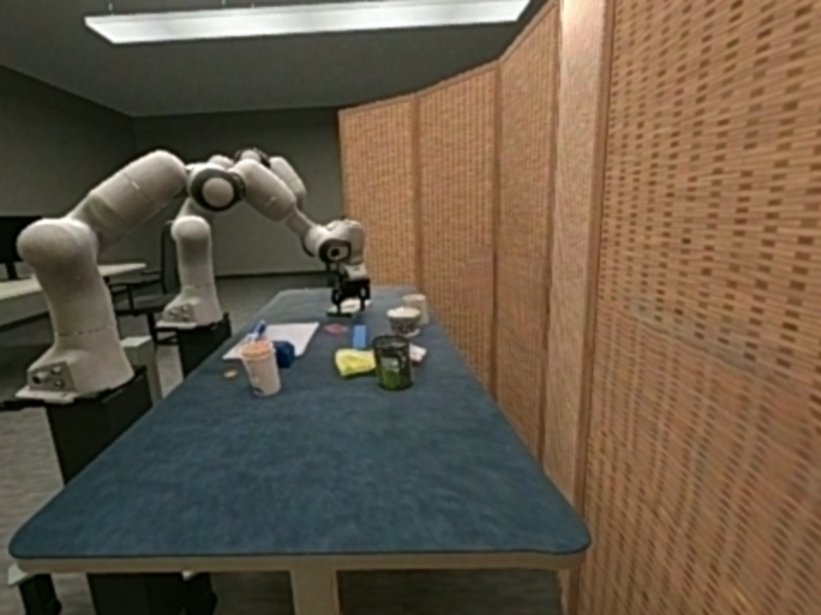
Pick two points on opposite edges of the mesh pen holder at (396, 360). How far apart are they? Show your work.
Actual size ≈ 13.0 cm
Edges: (390, 334), (393, 390)
Apparent size = √((393 − 390)² + (390 − 334)²) = 56 px
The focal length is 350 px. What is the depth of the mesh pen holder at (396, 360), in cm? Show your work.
Depth = focal length × actual size / apparent size = 350 × 13.0 / 56 = 81.2 cm
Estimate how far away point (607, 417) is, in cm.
66.6
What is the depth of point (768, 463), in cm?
37.6
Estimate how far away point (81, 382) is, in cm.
77.6
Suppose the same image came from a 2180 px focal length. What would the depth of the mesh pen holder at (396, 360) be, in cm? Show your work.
Depth = focal length × actual size / apparent size = 2180 × 13.0 / 56 = 506.1 cm
